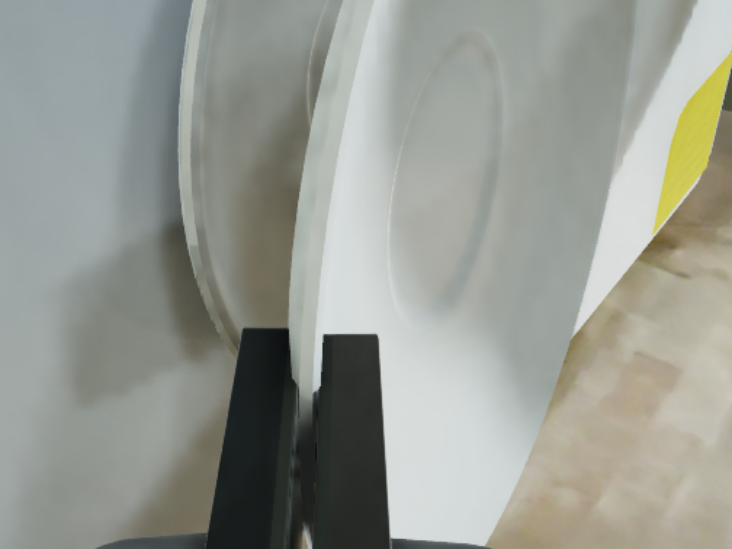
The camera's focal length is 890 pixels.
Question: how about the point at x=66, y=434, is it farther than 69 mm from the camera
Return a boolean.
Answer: true

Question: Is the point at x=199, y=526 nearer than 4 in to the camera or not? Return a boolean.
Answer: false

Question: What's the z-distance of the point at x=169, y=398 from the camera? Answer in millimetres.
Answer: Approximately 193 mm.

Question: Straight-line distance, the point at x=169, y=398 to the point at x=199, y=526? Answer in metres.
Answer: Roughly 0.044 m.

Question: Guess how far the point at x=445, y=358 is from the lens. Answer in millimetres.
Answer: 172 mm from the camera.

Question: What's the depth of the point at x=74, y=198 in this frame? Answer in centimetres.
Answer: Its depth is about 15.3 cm.

